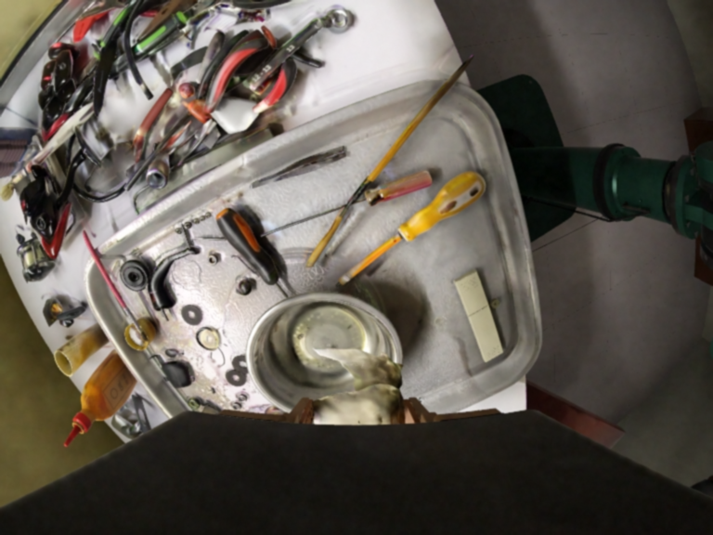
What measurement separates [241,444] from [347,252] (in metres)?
0.220

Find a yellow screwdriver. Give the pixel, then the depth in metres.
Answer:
(459,194), 0.245 metres

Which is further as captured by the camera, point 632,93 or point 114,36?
point 632,93

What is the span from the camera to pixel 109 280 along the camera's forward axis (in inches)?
9.47

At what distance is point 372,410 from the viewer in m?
0.144

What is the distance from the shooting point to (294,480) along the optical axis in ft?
0.185

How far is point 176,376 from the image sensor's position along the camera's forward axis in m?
0.298

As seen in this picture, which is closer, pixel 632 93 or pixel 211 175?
pixel 211 175

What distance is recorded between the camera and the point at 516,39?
0.878m

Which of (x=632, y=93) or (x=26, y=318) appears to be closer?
(x=26, y=318)

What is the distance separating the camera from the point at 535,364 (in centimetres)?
136.2

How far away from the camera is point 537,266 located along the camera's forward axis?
1184 millimetres

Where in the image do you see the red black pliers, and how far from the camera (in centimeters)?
[232, 115], 22.5 centimeters

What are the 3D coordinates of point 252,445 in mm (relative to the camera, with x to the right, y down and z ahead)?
(-28, 49, 72)

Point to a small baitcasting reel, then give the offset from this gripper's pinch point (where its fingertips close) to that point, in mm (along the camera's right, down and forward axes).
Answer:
[41,267], offset (-362, -80, 61)

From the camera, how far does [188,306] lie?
282 millimetres

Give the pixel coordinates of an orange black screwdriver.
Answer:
(265, 267)

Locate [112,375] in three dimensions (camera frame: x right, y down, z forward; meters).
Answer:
(-0.275, 0.122, 0.260)

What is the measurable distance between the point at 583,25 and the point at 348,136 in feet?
5.167

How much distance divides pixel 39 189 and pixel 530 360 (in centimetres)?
56.9

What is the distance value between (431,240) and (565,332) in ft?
4.888
